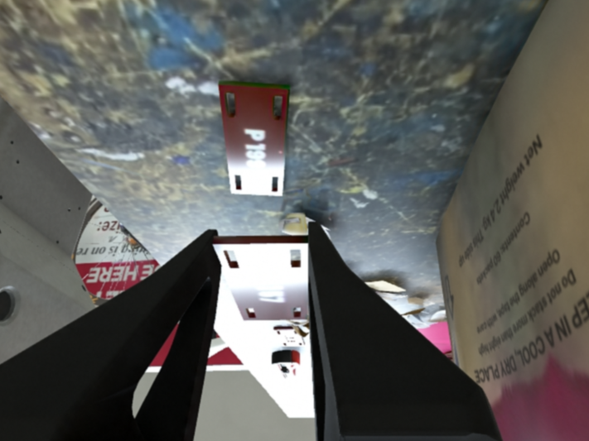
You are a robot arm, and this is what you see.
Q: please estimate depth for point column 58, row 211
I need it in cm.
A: 51.5 cm
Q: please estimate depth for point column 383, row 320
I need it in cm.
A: 6.9 cm
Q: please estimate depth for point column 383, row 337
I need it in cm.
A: 6.4 cm
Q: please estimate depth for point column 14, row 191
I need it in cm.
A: 44.4 cm
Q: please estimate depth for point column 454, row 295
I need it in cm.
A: 23.8 cm
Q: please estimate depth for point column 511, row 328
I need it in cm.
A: 16.8 cm
